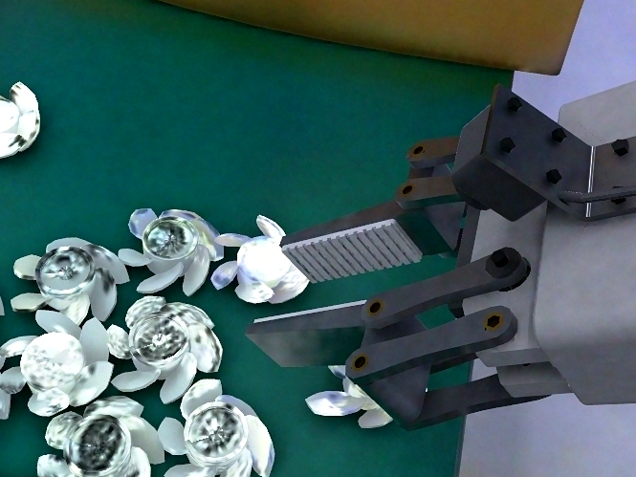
Is the gap between the camera and the fan at 262,259 smaller than 18 cm?
a: No
b: Yes
Answer: a
Is the gap between the camera and point 327,294 smaller than 20 cm?
a: No
b: Yes
Answer: a
Is the gap between the camera and point 92,148 smaller than 31 cm?
a: Yes
b: No
Answer: b
Is the gap between the camera and point 319,170 smaller than 30 cm?
a: No
b: Yes
Answer: a
